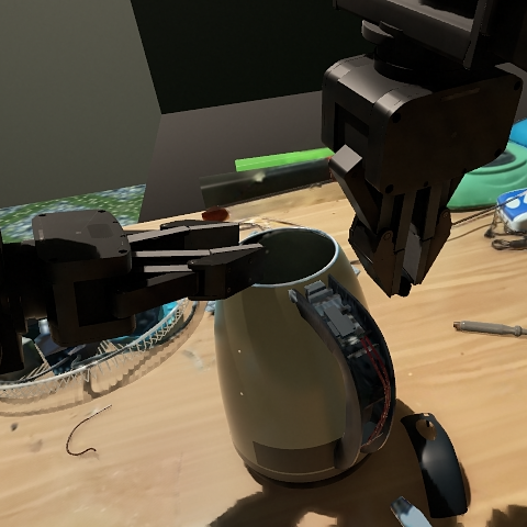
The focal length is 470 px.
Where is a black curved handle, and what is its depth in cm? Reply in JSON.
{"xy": [448, 478], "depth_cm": 38.1}
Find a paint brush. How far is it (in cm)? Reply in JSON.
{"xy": [408, 511], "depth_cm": 37.5}
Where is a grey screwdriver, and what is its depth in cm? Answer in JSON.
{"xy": [491, 326], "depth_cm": 55.0}
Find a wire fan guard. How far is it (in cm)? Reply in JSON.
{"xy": [34, 383], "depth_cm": 50.2}
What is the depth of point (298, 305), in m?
0.324
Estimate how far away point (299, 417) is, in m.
0.356
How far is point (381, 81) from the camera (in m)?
0.201
